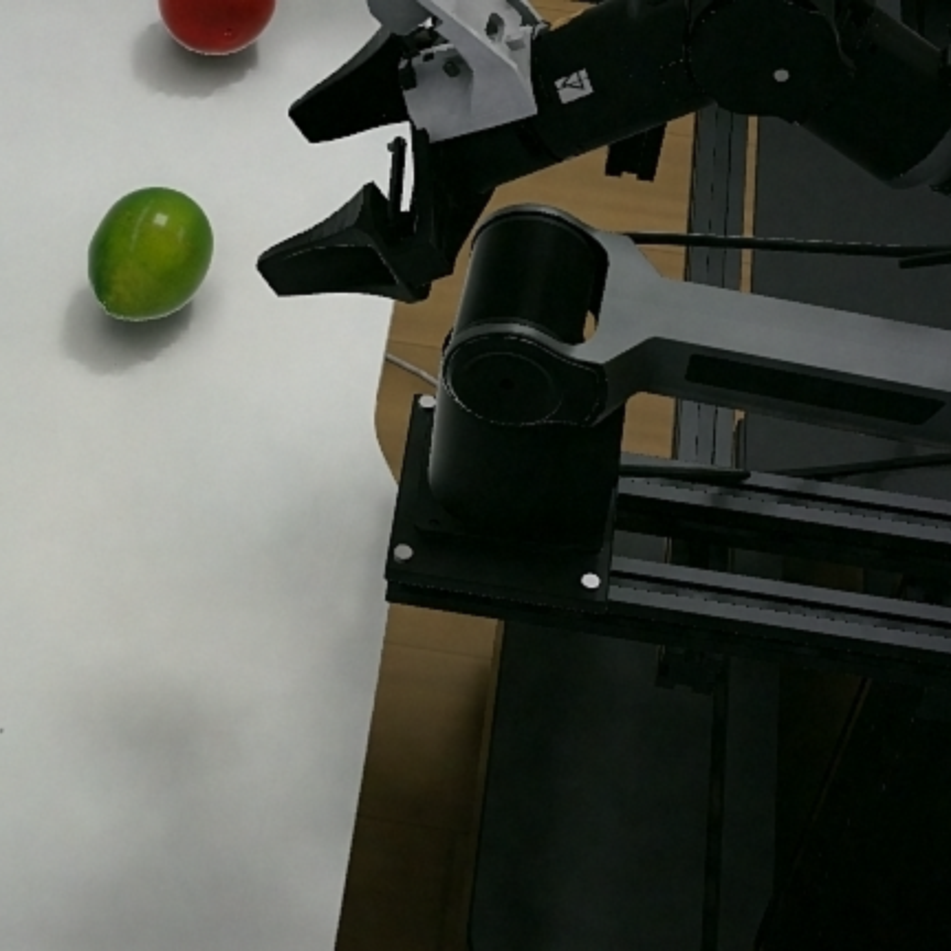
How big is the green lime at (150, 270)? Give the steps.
Physical size ≈ 7.5 cm
Edges: (150, 187), (150, 319)
Size in pixels = 319 - 187 = 132 px
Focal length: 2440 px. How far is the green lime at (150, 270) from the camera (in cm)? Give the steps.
Depth = focal length * physical size / size in pixels = 2440 * 7.5 / 132 = 138.6 cm
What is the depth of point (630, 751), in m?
1.89
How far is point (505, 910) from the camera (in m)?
1.79
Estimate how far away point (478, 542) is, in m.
1.23
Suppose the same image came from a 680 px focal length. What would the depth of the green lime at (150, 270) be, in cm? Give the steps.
Depth = focal length * physical size / size in pixels = 680 * 7.5 / 132 = 38.6 cm
